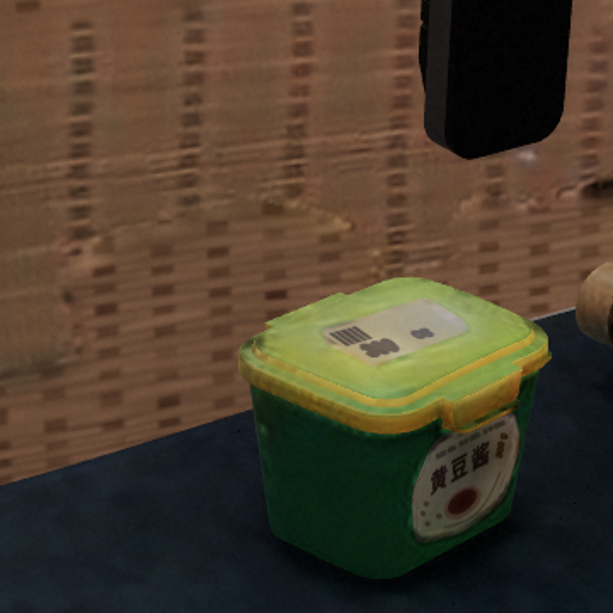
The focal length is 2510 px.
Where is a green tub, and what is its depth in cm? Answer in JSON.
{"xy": [360, 402], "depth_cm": 79.1}
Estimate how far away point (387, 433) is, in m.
0.787
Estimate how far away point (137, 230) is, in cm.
145.7
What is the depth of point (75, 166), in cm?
142.4
